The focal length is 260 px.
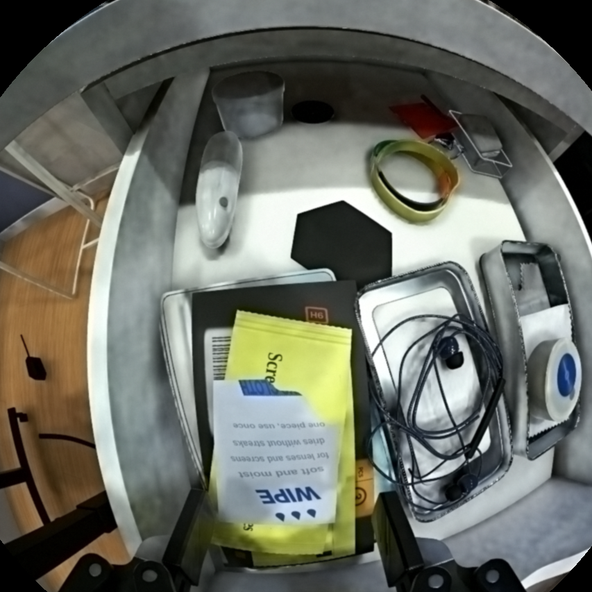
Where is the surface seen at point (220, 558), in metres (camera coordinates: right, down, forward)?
(-0.051, 0.170, 0.098)

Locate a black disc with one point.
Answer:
(316, 111)

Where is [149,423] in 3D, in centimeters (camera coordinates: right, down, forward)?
(-7.0, 5.9, 9.7)

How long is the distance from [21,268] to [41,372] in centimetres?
72.1

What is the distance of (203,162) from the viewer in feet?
0.468

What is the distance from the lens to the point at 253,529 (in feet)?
0.288

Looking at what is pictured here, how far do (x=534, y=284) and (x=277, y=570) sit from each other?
28.2 centimetres

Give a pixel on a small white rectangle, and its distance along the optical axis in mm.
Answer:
(296, 473), 98 mm

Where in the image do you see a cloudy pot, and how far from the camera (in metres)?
(239, 104), 0.147 metres

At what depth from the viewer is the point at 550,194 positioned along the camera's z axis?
0.411 feet

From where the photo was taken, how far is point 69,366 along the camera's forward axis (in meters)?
0.710

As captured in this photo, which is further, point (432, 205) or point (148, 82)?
point (432, 205)

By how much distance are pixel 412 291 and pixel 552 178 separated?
172 millimetres

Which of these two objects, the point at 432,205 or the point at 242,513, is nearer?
the point at 242,513

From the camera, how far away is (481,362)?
5.18 inches

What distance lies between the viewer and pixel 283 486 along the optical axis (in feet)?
0.315

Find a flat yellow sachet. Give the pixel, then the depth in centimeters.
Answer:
(316,360), 11.7 centimeters

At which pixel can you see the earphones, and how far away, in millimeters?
[465,484], 100 millimeters

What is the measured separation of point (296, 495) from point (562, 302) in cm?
23.7

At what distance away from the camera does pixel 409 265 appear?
0.497 feet

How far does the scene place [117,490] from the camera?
0.209 ft

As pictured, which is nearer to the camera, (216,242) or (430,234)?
(216,242)
